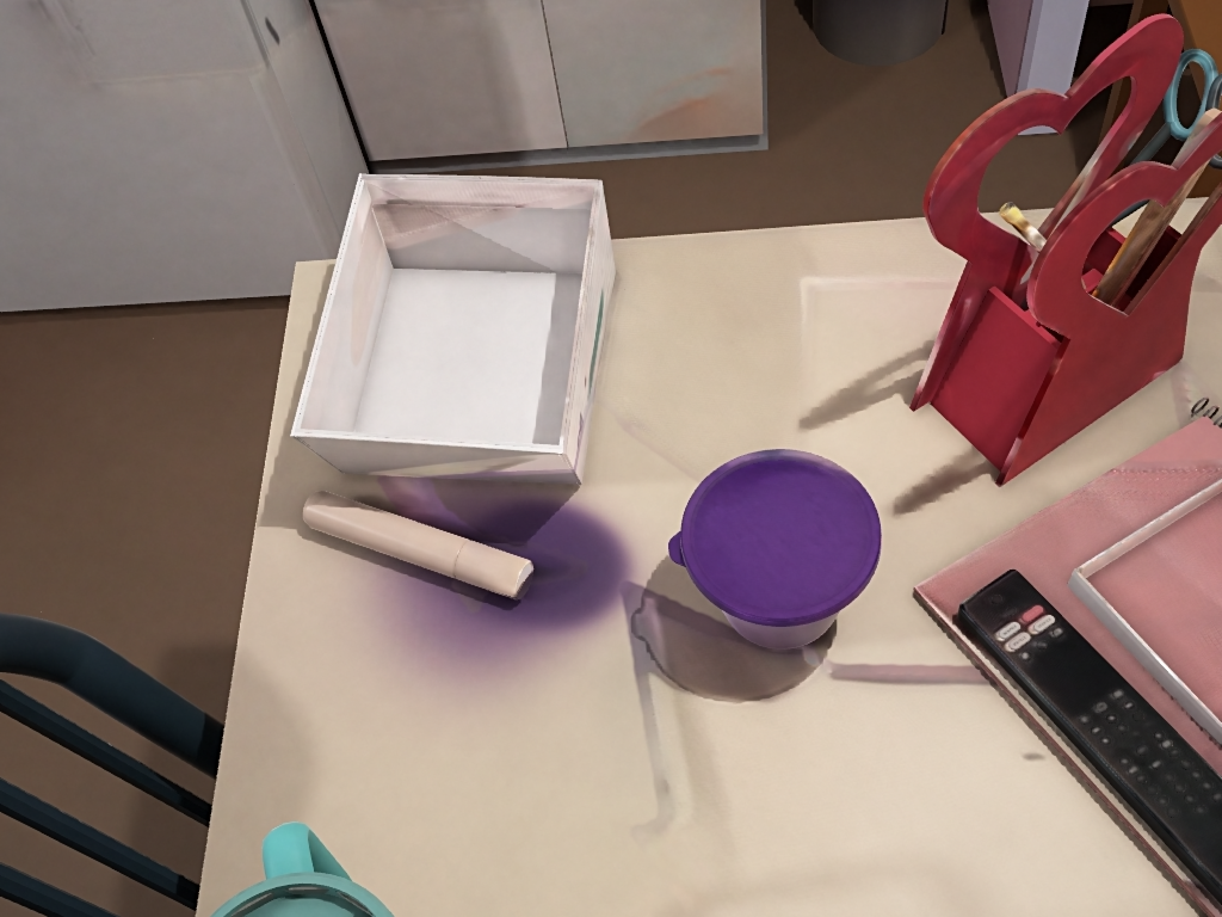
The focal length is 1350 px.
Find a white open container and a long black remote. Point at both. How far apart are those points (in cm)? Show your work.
White open container: at (458, 362), depth ≈ 95.2 cm
Long black remote: at (1146, 756), depth ≈ 72.4 cm
Difference across the image ≈ 45.5 cm
Depth difference = 95.2 − 72.4 = 22.8 cm
Straight-line distance = √(difference across the image² + depth difference²) = √(45.5² + 22.8²) = 50.9 cm
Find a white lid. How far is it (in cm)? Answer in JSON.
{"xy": [1148, 529], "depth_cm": 80.2}
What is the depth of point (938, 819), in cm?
74.0
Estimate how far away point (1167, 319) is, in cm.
82.5
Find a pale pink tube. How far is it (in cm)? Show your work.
Pixel: (419, 549)
Opposite edges: (304, 505), (530, 582)
Apparent size = √((530 − 304)² + (582 − 505)²) = 239 px
True size ≈ 15.9 cm
Depth = focal length × true size / apparent size = 1350 × 15.9 / 239 = 89.8 cm
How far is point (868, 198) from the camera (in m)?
2.043
